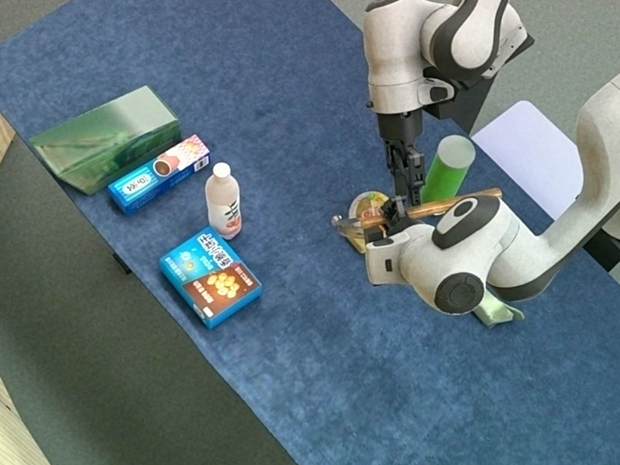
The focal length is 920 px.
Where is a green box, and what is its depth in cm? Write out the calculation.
Position in the image: (95, 164)
Edge pixels: (52, 170), (174, 113)
Size in the image = √((174 − 52)² + (170 − 113)²) = 135 px
Physical size ≈ 27.3 cm
Depth = focal length × physical size ÷ size in the image = 920 × 27.3 ÷ 135 = 186.0 cm
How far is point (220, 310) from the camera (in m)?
1.75
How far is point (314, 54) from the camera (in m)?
2.04
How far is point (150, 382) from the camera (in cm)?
251.4
